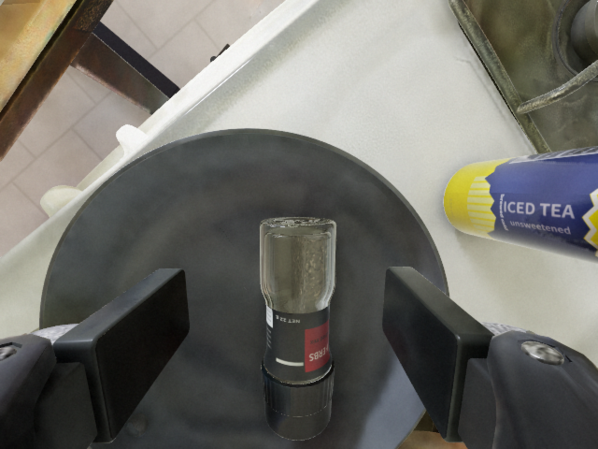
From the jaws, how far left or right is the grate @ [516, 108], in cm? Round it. 17 centimetres to the right
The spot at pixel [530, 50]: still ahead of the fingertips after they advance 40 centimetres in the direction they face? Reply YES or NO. NO
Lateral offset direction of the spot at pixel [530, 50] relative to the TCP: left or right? right
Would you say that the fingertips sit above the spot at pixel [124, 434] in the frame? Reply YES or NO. YES
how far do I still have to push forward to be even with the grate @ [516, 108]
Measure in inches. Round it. around 6 inches
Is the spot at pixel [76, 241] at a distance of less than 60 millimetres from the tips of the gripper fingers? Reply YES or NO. NO
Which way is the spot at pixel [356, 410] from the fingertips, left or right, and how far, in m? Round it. 0.04 metres to the right
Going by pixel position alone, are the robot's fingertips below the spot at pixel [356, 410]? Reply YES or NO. NO
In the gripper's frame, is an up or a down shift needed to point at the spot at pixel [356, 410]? down
